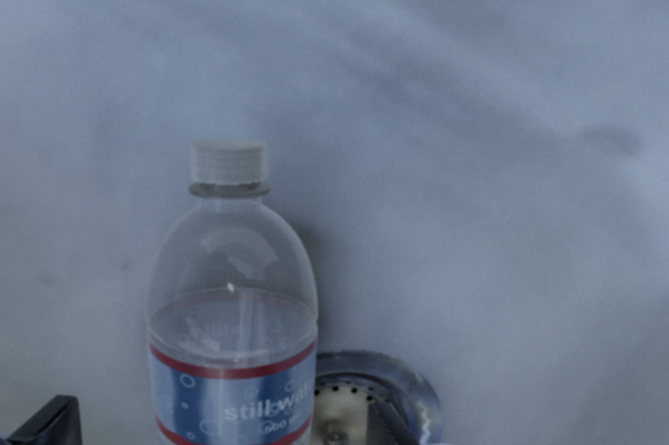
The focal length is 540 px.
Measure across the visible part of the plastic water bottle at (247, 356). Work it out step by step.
True size ≈ 6.2 cm
Opposite edges: (148, 352), (316, 359)
Apparent size = √((316 - 148)² + (359 - 352)²) = 168 px
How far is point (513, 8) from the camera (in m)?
0.14
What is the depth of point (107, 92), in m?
0.22
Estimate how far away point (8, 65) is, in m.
0.21
